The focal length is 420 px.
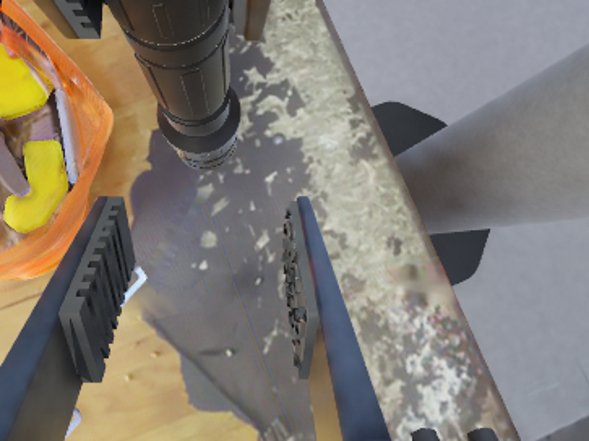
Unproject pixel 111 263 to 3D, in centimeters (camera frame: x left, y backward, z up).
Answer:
(4.6, -10.0, -1.0)

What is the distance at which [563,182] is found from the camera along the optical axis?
456 millimetres

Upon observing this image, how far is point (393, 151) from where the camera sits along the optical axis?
1159mm

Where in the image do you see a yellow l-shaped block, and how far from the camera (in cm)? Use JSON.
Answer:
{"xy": [26, 213], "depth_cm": 23.7}

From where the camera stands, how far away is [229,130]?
6.11 inches

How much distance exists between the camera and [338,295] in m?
0.089

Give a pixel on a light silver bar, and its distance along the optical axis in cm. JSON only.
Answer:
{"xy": [64, 117], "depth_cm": 24.7}

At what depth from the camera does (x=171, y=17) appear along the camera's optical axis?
0.230ft

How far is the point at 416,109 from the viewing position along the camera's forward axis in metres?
1.178

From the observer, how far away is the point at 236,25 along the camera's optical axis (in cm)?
7.5

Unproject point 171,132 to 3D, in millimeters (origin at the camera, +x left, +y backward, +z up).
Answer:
(47, -150, 34)

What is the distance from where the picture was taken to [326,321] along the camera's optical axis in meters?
0.084
